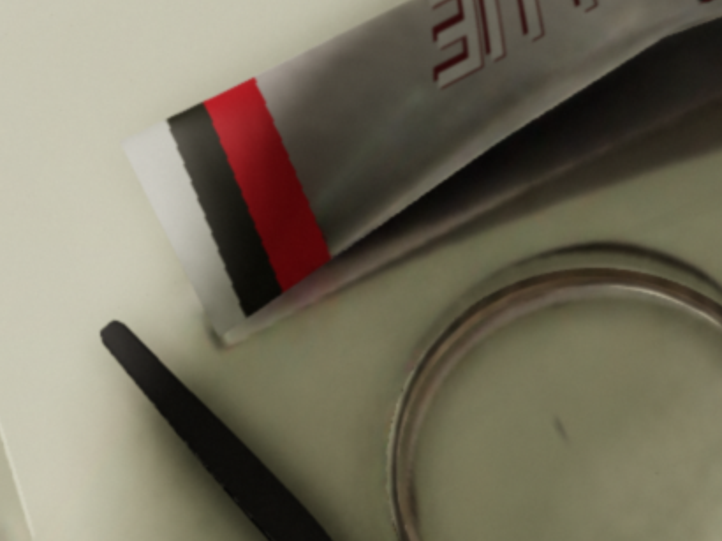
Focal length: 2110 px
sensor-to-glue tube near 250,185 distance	44.9 centimeters
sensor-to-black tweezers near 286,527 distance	41.7 centimeters
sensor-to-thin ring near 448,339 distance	43.5 centimeters
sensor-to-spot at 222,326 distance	44.3 centimeters
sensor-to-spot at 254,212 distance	44.8 centimeters
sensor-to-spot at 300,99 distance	45.1 centimeters
